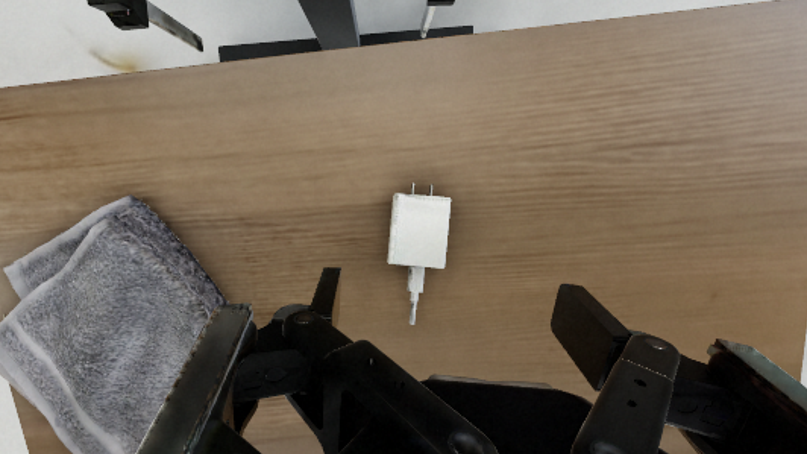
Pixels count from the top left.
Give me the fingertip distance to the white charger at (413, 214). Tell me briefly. 9.5 cm away.
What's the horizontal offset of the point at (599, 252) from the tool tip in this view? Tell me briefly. 13.4 cm to the right.
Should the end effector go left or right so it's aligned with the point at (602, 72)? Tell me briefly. Going by the photo, right.
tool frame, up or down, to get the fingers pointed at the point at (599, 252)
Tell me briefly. It's down.
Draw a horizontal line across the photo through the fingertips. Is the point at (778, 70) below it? No.
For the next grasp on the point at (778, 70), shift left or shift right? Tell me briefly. Confirmed: right.
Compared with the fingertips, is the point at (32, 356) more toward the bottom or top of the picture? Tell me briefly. The point at (32, 356) is closer to the bottom edge than the fingertips.
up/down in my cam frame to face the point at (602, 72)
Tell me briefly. Up, toward the point at (602, 72).
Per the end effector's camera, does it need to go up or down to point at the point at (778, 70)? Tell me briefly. Shift up, then it points at the point at (778, 70).
